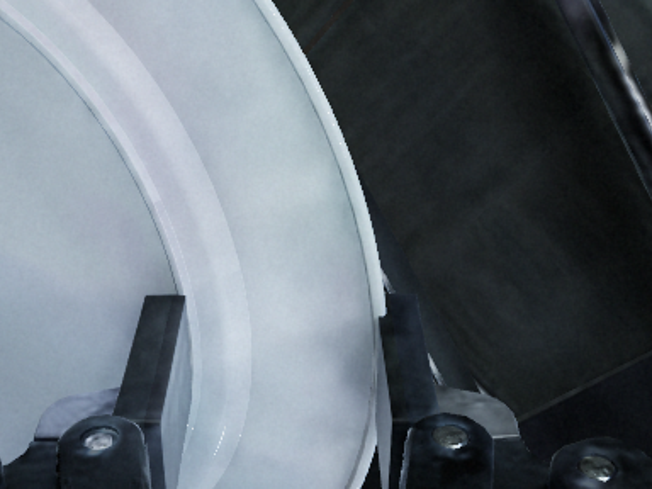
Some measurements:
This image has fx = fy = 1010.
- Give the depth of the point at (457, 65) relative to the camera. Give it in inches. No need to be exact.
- The point at (457, 65) sits about 37 inches away.
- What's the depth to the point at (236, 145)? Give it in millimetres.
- It's 165 millimetres away.
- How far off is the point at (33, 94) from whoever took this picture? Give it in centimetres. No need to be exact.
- 17 centimetres, roughly.
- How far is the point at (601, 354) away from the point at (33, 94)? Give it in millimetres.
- Just about 857 millimetres.
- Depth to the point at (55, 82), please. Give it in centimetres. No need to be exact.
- Close to 17 centimetres.
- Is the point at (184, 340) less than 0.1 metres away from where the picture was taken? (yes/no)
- no
